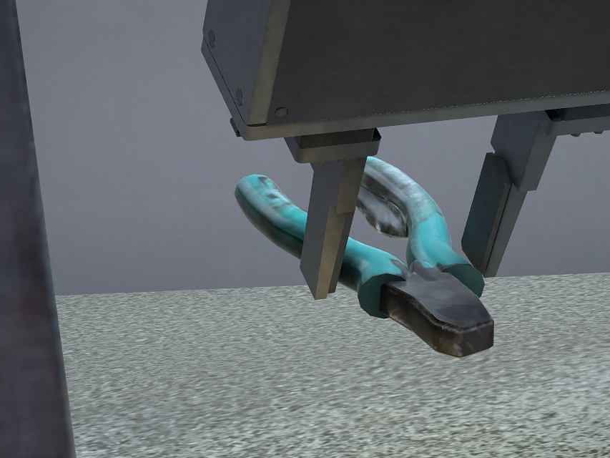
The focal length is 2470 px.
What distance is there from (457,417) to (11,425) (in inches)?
28.47

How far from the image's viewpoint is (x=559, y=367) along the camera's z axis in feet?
3.927

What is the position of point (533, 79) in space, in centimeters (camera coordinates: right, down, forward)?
(6.9, -4.5, 74.3)

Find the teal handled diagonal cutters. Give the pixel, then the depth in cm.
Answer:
(440, 295), 77.9 cm

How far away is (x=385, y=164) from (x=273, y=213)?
0.061m

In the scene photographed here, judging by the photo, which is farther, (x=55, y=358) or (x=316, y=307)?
(x=316, y=307)

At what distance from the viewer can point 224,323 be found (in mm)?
1430

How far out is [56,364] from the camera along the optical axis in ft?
1.374

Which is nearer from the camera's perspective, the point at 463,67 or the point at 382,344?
the point at 463,67

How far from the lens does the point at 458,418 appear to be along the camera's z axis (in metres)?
1.114

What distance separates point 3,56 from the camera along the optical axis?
408mm

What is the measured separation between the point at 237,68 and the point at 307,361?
58.1 centimetres

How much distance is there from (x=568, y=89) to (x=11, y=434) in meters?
0.377

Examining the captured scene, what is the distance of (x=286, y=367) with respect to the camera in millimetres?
1278

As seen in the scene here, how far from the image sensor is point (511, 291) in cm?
141.9

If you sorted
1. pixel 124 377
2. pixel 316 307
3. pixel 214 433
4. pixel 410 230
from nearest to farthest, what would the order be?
1. pixel 410 230
2. pixel 214 433
3. pixel 124 377
4. pixel 316 307

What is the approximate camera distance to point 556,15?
0.727 metres

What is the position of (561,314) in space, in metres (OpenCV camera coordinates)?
(0.138, 0.046, 1.331)
